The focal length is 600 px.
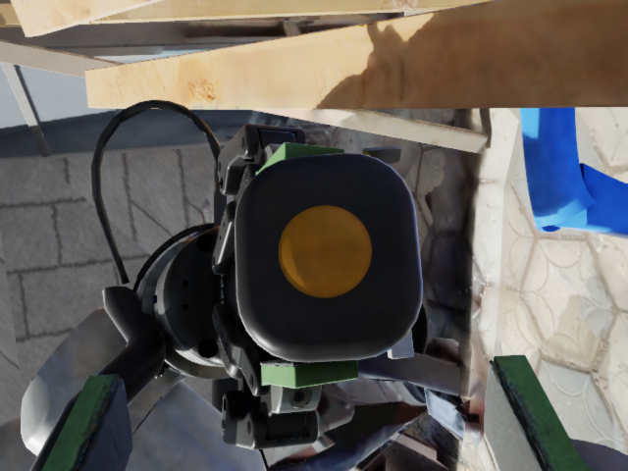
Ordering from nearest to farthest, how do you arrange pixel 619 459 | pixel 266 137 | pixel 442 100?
pixel 619 459
pixel 266 137
pixel 442 100

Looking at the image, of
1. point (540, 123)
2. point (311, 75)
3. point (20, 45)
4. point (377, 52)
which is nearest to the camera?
point (377, 52)

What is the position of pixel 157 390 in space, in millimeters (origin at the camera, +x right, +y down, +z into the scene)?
(-103, 102, 396)

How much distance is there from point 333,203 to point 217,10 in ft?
4.39

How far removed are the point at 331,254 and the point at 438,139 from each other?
139.6cm

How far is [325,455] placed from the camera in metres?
1.89

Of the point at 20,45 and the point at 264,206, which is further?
the point at 20,45

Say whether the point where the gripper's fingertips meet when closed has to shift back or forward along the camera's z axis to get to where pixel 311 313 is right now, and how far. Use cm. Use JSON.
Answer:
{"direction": "forward", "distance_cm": 2.6}

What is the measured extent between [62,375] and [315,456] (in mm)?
1624

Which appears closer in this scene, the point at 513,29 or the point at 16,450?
the point at 513,29

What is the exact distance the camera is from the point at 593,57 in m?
0.26

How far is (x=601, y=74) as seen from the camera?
253 millimetres

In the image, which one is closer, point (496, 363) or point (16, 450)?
point (496, 363)

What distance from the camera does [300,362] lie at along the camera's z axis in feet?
0.64

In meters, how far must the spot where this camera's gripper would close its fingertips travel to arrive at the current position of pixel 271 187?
0.06

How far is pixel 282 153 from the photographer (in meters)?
0.21

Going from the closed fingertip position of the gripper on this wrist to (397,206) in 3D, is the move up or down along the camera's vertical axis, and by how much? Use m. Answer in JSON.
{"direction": "up", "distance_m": 0.044}

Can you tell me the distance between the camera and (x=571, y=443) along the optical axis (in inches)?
4.51

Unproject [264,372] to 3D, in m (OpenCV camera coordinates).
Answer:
(-0.019, 0.051, 0.224)

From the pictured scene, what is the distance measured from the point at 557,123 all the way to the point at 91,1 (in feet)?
1.48

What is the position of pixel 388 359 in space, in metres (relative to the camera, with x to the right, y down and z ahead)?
(0.212, 0.356, 1.717)

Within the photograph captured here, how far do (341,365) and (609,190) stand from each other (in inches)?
14.81

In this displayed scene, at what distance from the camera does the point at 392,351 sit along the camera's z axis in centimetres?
34.6

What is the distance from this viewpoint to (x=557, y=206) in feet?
1.56

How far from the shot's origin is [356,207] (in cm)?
19.0

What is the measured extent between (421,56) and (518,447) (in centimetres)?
25.6

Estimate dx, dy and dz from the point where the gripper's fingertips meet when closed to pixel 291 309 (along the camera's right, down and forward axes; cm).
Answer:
(-0.5, -1.2, 2.7)
